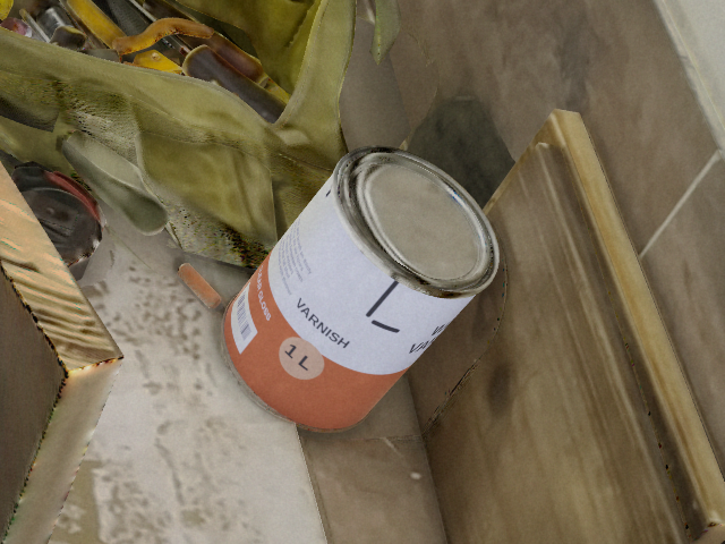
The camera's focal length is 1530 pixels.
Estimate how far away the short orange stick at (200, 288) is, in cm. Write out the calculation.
Real size ≈ 3.3 cm
Endpoints: (180, 266), (217, 305)
Size in the image = √((217 - 180)² + (305 - 266)²) = 54 px
Distance = focal length × real size / size in the image = 1530 × 3.3 / 54 = 93.5 cm
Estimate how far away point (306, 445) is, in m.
0.90
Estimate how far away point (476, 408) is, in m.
0.88
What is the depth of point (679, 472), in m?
0.74
